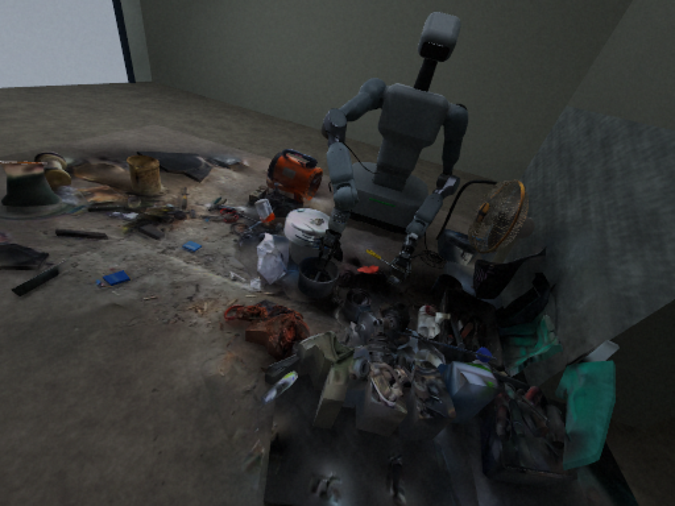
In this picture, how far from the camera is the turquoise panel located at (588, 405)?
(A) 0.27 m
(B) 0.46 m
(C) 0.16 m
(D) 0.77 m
D
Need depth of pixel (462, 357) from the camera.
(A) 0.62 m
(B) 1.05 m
B
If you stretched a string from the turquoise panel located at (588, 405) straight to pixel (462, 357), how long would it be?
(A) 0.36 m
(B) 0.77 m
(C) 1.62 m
A
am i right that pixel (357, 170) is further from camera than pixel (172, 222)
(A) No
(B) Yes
B
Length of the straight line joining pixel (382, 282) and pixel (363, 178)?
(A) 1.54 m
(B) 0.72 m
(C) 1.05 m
B
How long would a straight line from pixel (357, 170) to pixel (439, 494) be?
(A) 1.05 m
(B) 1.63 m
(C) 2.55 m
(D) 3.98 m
B
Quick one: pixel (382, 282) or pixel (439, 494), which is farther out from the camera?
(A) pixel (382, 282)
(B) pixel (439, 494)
A
